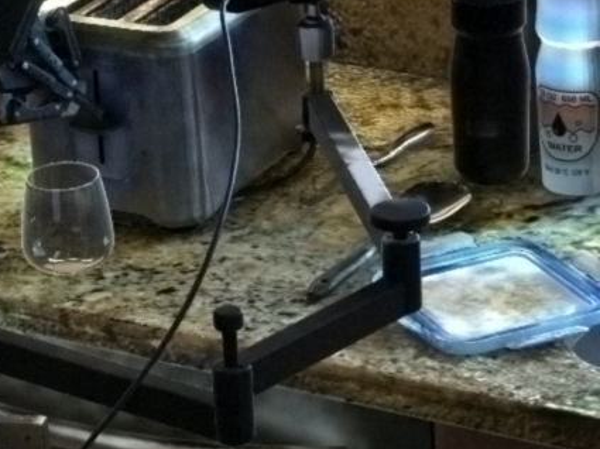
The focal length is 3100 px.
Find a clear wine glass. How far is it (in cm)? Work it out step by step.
Pixel: (67, 194)
Endpoints: (21, 218), (111, 218)
Span in the image = 111 - 21 = 90 px
Actual span ≈ 8.1 cm
Depth = focal length × actual span / span in the image = 3100 × 8.1 / 90 = 279.0 cm
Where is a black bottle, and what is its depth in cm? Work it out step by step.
Pixel: (500, 109)
Endpoints: (450, 89), (529, 89)
Span in the image = 529 - 450 = 79 px
Actual span ≈ 7.3 cm
Depth = focal length × actual span / span in the image = 3100 × 7.3 / 79 = 286.5 cm
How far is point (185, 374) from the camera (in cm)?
274.3
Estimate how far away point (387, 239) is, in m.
2.124
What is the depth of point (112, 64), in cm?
279.9
